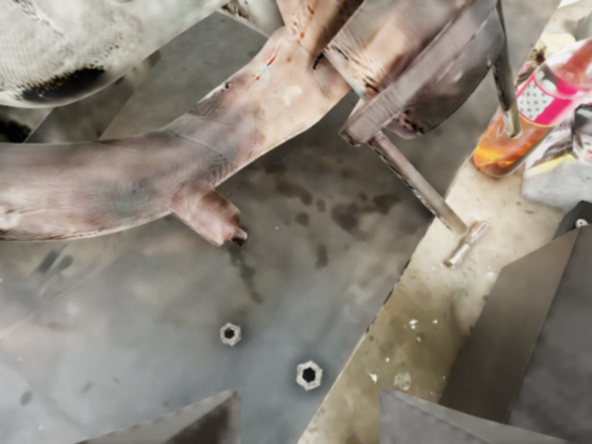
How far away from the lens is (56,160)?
0.11 meters

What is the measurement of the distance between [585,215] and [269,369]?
2.838 feet

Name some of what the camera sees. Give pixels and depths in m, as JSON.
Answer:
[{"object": "metal nut", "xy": [318, 373], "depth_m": 0.144}]

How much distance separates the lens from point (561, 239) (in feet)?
1.67

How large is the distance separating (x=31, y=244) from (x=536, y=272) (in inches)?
24.98

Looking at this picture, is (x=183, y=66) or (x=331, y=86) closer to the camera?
(x=331, y=86)

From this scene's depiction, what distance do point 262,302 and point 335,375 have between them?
0.05 m

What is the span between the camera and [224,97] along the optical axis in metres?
0.15

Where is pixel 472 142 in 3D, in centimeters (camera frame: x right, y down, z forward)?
(11.3, -5.1, 20.7)

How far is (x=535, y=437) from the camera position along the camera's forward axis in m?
0.04

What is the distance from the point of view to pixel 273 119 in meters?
0.16

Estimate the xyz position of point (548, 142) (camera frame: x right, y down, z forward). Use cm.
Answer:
(56.6, -17.8, 72.6)

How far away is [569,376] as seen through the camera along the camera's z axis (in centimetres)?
39.0

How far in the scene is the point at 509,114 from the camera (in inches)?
7.70

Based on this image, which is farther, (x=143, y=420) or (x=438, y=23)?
(x=143, y=420)

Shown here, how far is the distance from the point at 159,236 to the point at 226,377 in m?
0.08

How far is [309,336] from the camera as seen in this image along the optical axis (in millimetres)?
157

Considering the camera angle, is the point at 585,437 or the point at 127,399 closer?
the point at 127,399
